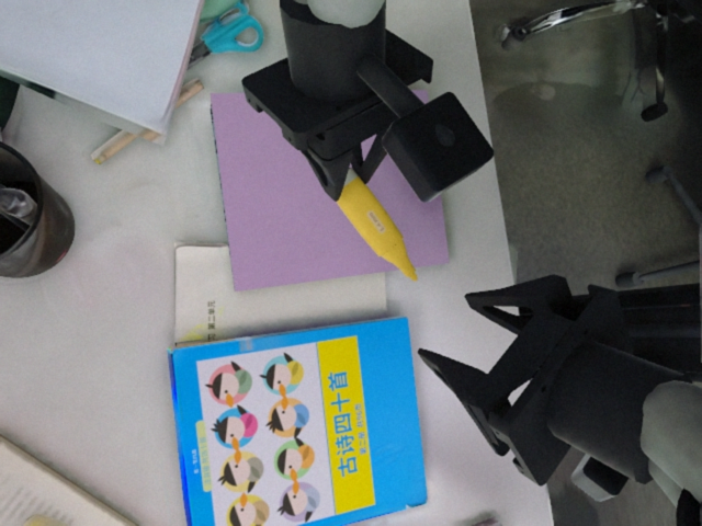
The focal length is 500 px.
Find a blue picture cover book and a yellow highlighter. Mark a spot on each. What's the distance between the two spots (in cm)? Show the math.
Blue picture cover book: at (263, 396), depth ≈ 41.7 cm
Yellow highlighter: at (376, 230), depth ≈ 37.9 cm
Gap across the image ≈ 16.5 cm
Depth gap = 41.7 - 37.9 = 3.8 cm
Distance = √(gap across the image² + depth gap²) = √(16.5² + 3.8²) = 16.9 cm
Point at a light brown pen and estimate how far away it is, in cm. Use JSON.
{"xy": [113, 149], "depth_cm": 41.8}
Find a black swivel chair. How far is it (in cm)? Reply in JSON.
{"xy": [631, 279], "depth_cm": 137.4}
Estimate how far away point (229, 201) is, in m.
0.428
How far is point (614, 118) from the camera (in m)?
1.510
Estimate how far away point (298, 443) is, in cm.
42.5
